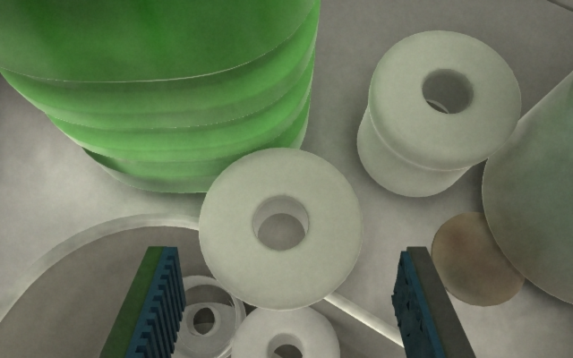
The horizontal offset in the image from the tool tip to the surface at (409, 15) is 6.7 centimetres to the right.
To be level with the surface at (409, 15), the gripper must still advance 15.0 centimetres.
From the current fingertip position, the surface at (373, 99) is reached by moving 3.3 centimetres to the right, 3.7 centimetres up and 5.7 centimetres forward.
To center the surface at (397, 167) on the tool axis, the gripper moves 4.6 centimetres to the right and 0.7 centimetres up.
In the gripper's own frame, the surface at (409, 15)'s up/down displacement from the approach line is 4.9 centimetres up.
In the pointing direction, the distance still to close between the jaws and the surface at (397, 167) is 5.7 centimetres.
